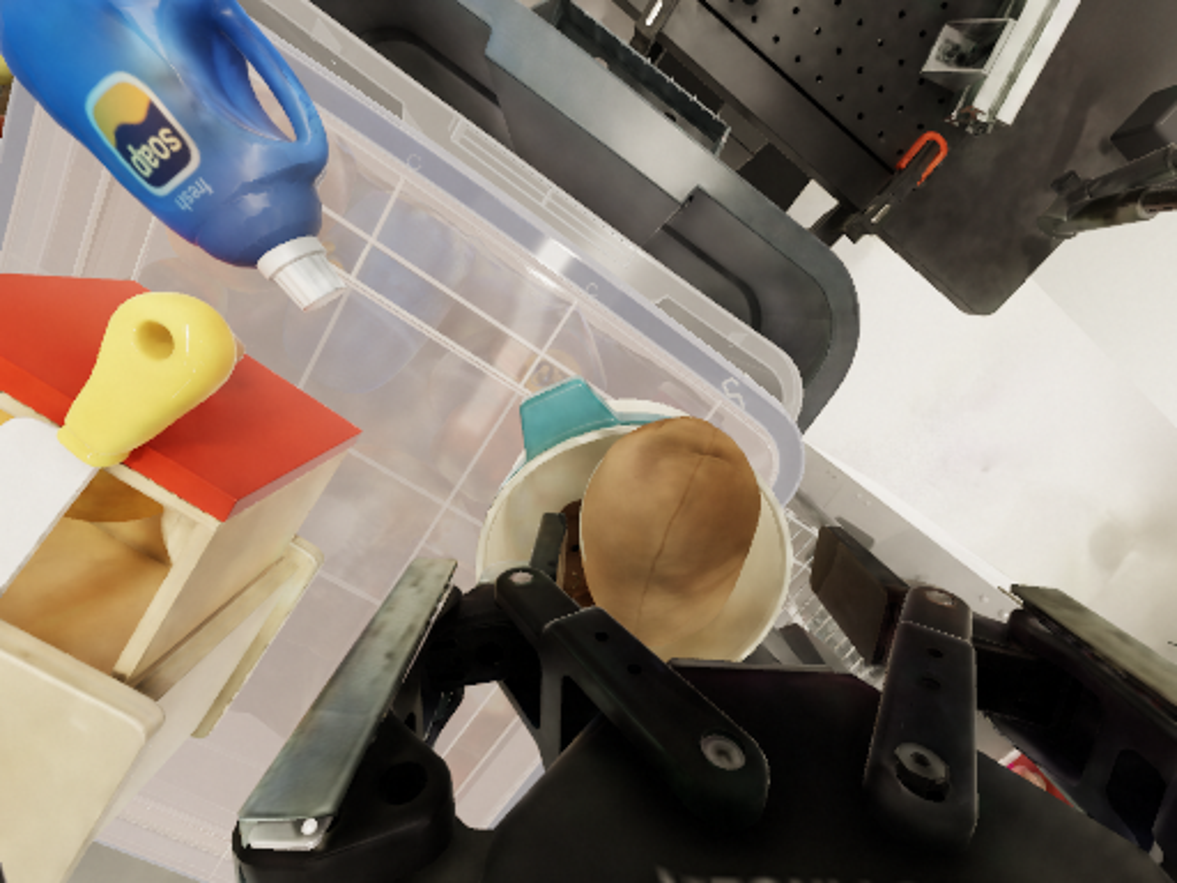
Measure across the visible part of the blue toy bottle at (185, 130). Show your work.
Actual size ≈ 7.2 cm
Opposite edges: (128, 191), (270, 42)
Apparent size = √((270 − 128)² + (191 − 42)²) = 206 px
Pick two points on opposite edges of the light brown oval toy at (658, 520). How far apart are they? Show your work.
Actual size ≈ 5.8 cm
Opposite edges: (591, 476), (739, 575)
Apparent size = √((739 − 591)² + (575 − 476)²) = 178 px
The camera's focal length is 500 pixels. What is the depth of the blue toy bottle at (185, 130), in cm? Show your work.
Distance = focal length × actual size / apparent size = 500 × 7.2 / 206 = 17.5 cm
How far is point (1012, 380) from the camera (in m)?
1.261
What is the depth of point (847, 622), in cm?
13.5
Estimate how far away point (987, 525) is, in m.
1.380
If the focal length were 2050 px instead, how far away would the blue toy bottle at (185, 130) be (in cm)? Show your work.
Distance = focal length × actual size / apparent size = 2050 × 7.2 / 206 = 71.7 cm
